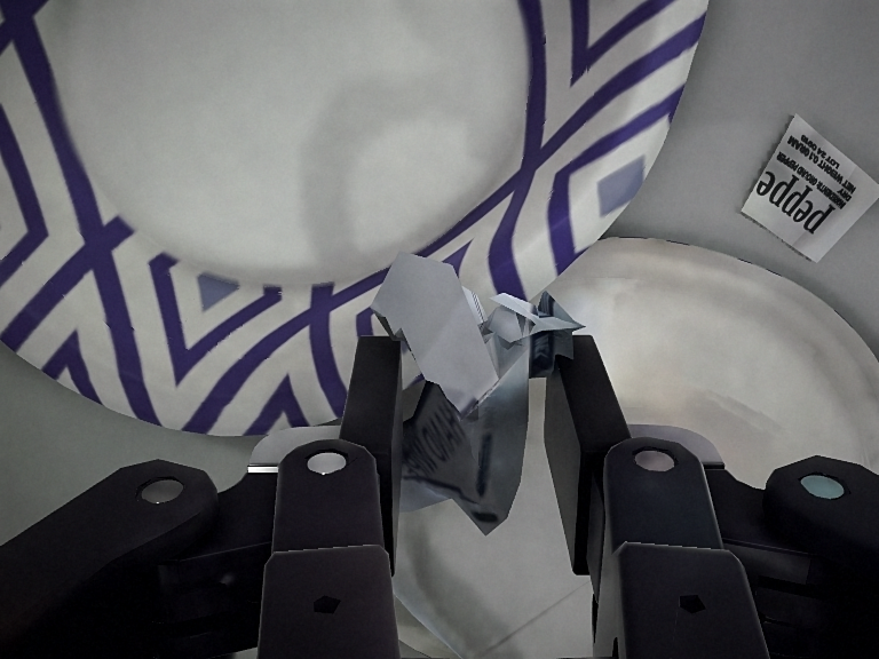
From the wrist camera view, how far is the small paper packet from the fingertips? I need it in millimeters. 113 millimetres.
